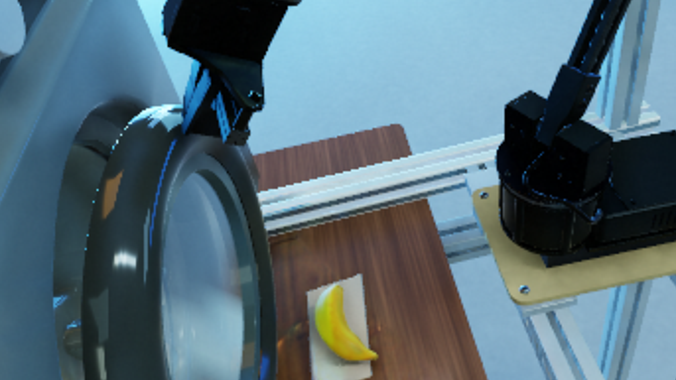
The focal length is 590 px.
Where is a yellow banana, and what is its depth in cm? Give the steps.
Position in the image: (330, 302)
Endpoints: (321, 293), (356, 360)
Span in the image = sqrt((356 - 321)^2 + (360 - 293)^2) = 76 px
Physical span: about 7.4 cm
Depth = focal length * physical span / span in the image = 590 * 7.4 / 76 = 57.4 cm
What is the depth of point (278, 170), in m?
0.781
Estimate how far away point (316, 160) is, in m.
0.786
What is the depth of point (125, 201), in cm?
27.5
